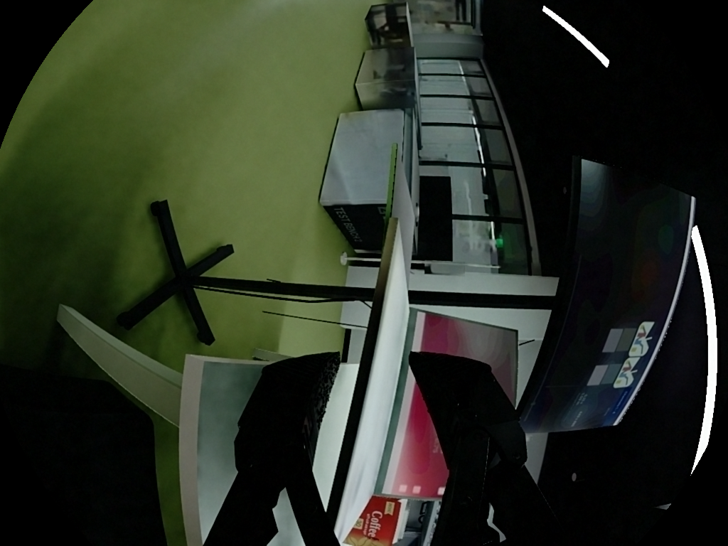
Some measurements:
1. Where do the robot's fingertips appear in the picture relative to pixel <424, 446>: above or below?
above
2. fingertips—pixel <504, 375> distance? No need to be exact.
0.43 m
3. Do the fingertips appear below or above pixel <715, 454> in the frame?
above
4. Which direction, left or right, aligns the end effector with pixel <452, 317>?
right
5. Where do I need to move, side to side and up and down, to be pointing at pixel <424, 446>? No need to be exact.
right 0.10 m, down 0.30 m
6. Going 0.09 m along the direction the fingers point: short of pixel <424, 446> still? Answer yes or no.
yes
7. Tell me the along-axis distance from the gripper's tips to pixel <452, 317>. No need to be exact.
0.33 m
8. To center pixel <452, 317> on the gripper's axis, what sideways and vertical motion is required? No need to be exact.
right 0.17 m, down 0.13 m
